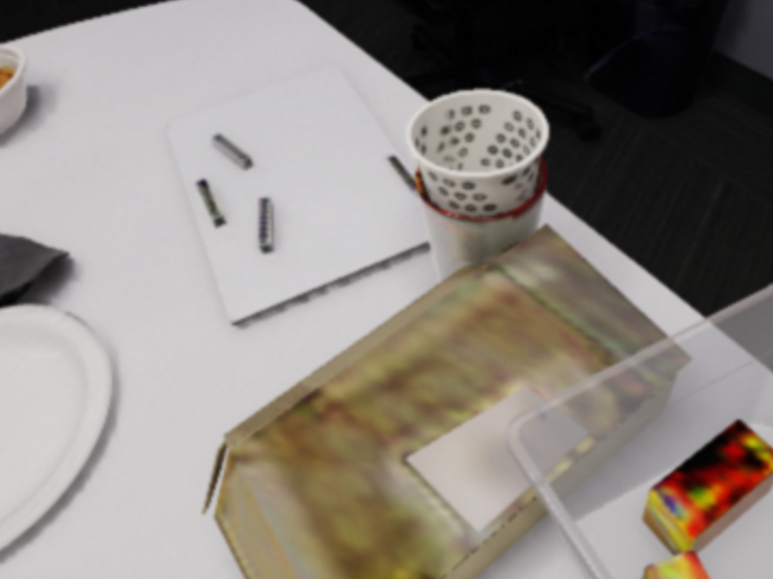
Input: 2 centimetres: is the small multicolored block at (711, 489) wider than that? Write 1 for yes and 0 for no.
Output: 1
Input: Distance of the small multicolored block at (711, 489) from the lens in cm? Number only.
Output: 37.6
Input: How long is the small multicolored block at (711, 489) in actual size in cm? Number only.
Output: 7.9
